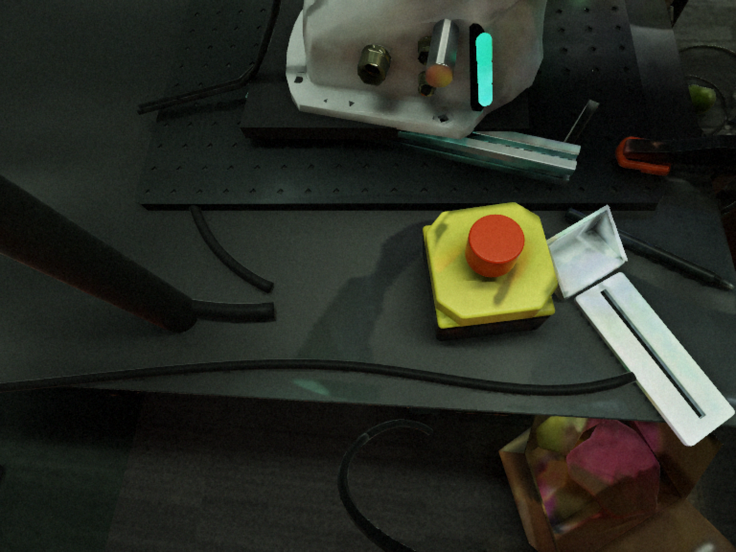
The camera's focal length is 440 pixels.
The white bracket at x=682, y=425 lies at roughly 11.6 inches from the camera.
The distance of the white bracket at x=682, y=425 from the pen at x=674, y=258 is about 4.8 inches.
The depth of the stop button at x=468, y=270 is 11.4 inches.
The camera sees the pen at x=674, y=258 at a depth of 13.1 inches.
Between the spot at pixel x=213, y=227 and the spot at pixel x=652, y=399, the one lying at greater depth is the spot at pixel x=213, y=227.
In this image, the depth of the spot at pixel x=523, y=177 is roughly 14.5 inches.
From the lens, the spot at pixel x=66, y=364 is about 14.4 inches away.
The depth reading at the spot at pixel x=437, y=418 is 39.2 inches.
